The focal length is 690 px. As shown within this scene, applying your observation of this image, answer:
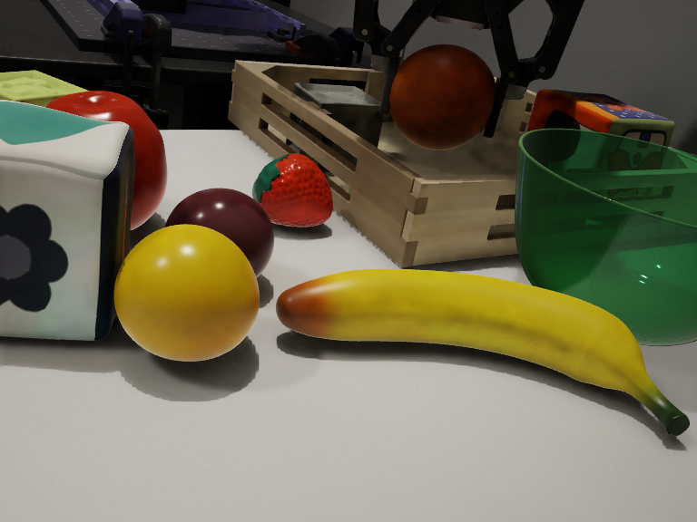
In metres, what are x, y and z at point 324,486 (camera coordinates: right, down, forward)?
(-0.008, 0.079, 0.242)

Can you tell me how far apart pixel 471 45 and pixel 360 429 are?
1714 millimetres

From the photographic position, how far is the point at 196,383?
0.919ft

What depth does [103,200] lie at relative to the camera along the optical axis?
0.851 feet

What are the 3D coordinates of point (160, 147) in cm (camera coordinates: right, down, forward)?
(-10.2, -6.2, 37.4)

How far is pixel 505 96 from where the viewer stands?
45.4 centimetres

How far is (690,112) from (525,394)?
1205 mm

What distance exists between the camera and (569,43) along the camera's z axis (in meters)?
1.55

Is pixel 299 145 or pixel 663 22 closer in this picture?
pixel 299 145

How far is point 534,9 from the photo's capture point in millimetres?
1633

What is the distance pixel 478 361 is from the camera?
1.091ft

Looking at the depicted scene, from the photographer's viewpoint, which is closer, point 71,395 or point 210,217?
point 71,395

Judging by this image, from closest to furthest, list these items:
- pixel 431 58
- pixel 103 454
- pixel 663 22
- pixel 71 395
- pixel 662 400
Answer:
pixel 103 454
pixel 71 395
pixel 662 400
pixel 431 58
pixel 663 22

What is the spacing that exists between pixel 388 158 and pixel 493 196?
0.221 feet

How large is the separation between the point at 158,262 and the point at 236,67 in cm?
36.7

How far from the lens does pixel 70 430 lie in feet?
0.80

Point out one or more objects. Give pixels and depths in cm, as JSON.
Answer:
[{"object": "yellow fruit", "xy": [166, 295], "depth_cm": 25.9}, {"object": "yellow banana toy", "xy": [408, 305], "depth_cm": 31.5}, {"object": "small red strawberry toy", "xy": [293, 191], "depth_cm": 40.9}, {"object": "toy orange", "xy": [427, 111], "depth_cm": 44.0}]

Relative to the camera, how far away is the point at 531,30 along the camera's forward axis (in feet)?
5.40
